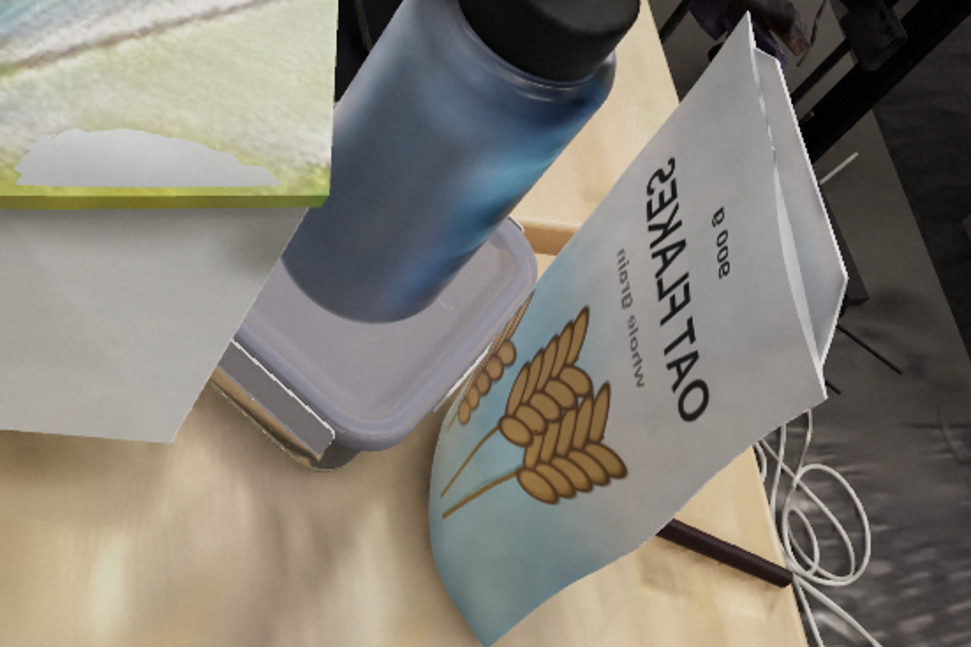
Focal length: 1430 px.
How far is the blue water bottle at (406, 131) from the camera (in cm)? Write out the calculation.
Physical size: about 8.6 cm
Endpoints: (349, 87), (510, 212)
Size in the image = sqrt((510 - 349)^2 + (212 - 87)^2) = 204 px
Distance from the camera = focal length * physical size / size in the image = 1430 * 8.6 / 204 = 60.3 cm
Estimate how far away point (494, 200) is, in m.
0.596
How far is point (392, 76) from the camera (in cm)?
56.9
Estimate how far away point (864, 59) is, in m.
1.549
